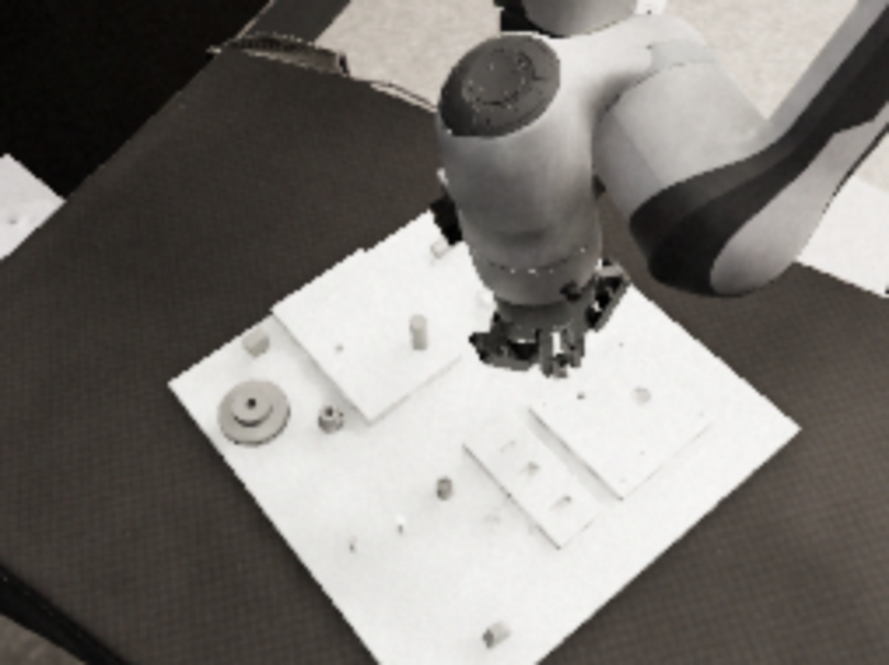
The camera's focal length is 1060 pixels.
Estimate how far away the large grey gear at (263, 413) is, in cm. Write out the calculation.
Physical size ≈ 6.2 cm
Opposite edges: (217, 413), (289, 413)
Size in the image = 289 - 217 = 72 px
Depth = focal length × physical size / size in the image = 1060 × 6.2 / 72 = 91.3 cm
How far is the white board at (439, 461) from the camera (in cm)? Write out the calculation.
Physical size ≈ 38.2 cm
Opposite edges: (304, 565), (650, 302)
Size in the image = √((650 - 304)² + (565 - 302)²) = 435 px
Depth = focal length × physical size / size in the image = 1060 × 38.2 / 435 = 93.1 cm
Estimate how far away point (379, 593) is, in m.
0.820
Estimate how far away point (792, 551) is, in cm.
82.3
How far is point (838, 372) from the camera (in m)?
0.915
